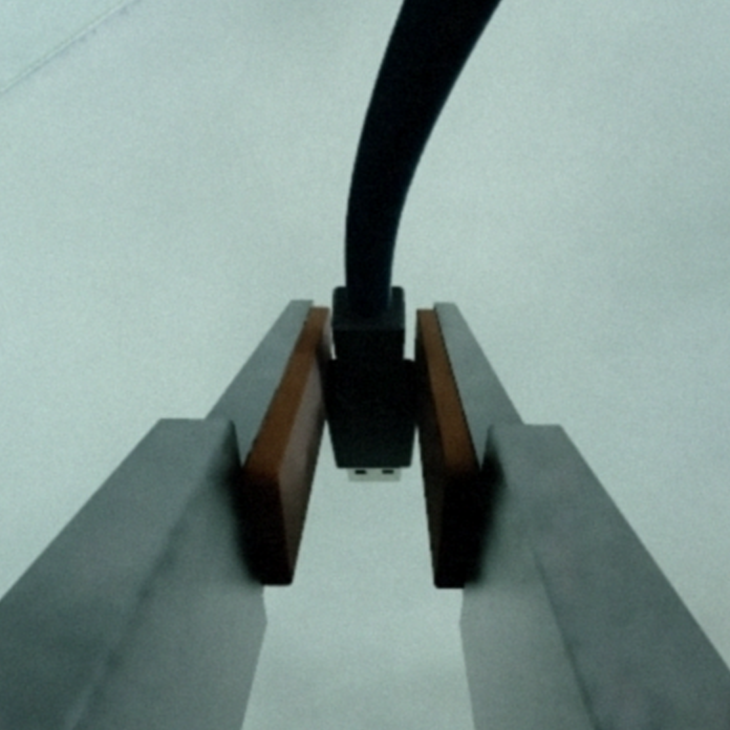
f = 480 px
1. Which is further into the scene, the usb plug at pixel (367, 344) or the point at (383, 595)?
point at (383, 595)
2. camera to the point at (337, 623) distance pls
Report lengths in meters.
0.232
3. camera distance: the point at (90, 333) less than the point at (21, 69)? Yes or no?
No.
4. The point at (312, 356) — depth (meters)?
0.064
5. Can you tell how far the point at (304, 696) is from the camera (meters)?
0.249
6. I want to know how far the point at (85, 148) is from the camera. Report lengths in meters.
0.185
